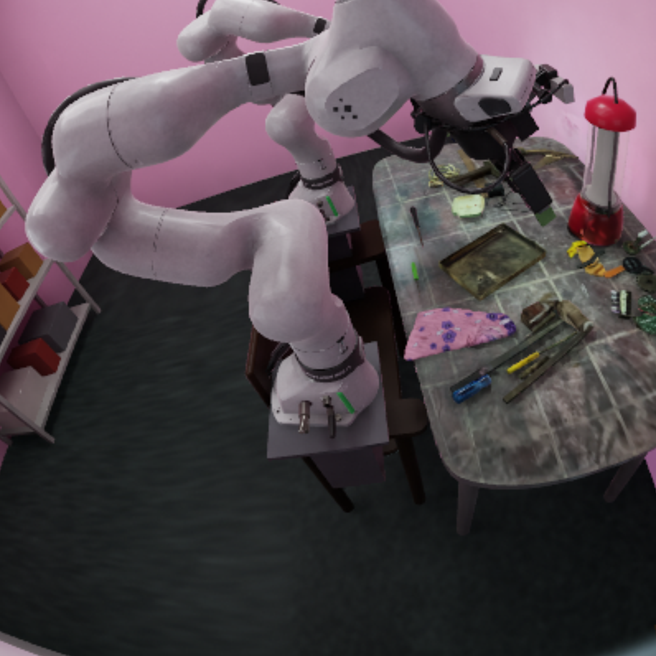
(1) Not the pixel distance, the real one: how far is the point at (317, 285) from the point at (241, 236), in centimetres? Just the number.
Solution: 14.1
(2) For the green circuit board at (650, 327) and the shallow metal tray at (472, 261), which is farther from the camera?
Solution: shallow metal tray
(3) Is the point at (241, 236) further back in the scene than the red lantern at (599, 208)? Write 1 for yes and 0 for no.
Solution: 0
